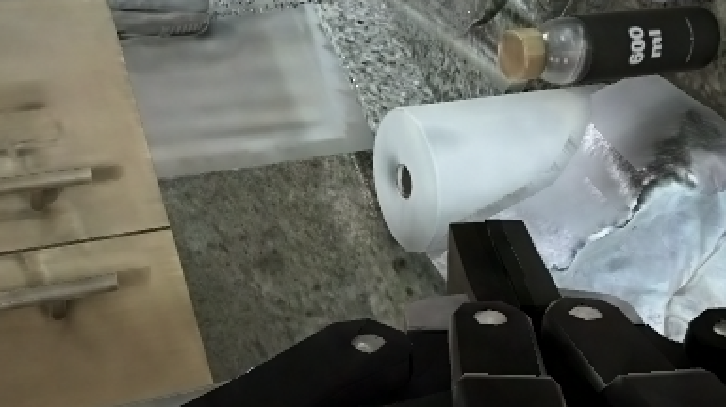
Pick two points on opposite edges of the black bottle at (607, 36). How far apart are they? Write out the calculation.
Real span ≈ 6.6 cm
Endpoints: (605, 11), (612, 78)
Span in pixels = √((612 - 605)² + (78 - 11)²) = 67 px
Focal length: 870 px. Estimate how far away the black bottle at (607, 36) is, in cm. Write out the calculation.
Distance = focal length × real span / span in pixels = 870 × 6.6 / 67 = 85.7 cm
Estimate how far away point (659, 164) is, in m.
0.844
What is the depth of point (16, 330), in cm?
55.8
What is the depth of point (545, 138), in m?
0.951
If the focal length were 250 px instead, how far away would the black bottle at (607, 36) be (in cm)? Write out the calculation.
Distance = focal length × real span / span in pixels = 250 × 6.6 / 67 = 24.6 cm
